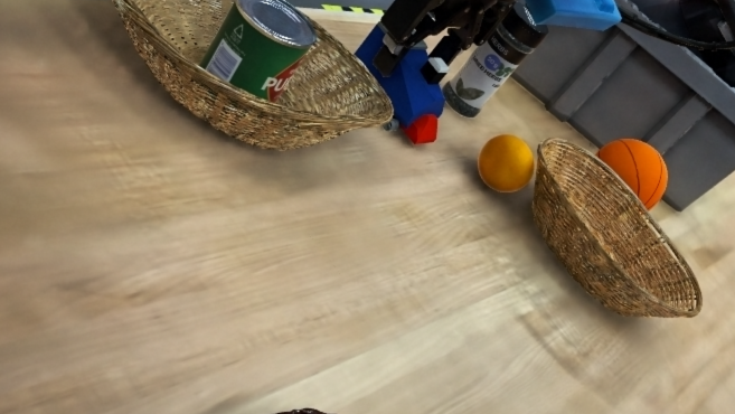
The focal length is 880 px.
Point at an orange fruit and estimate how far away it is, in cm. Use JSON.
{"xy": [502, 175], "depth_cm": 84.1}
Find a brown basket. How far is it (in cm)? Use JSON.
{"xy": [587, 248], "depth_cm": 80.8}
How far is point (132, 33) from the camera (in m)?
0.614
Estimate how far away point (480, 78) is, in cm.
91.9
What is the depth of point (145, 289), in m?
0.515
